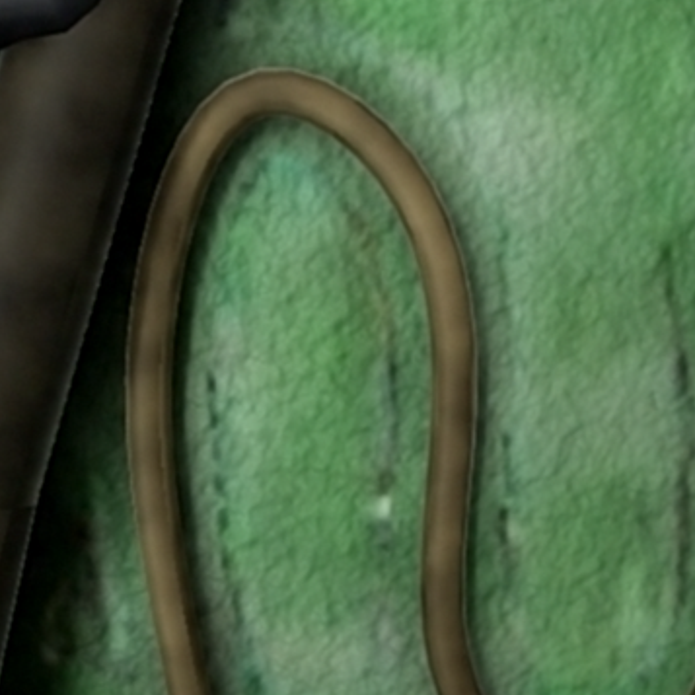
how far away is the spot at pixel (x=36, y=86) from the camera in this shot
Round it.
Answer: 13 centimeters
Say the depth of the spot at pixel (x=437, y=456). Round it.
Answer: 15 centimeters
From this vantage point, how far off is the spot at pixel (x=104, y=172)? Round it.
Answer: 13 centimeters
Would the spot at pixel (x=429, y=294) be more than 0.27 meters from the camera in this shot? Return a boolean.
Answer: False
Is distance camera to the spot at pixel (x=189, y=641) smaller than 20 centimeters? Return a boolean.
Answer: True
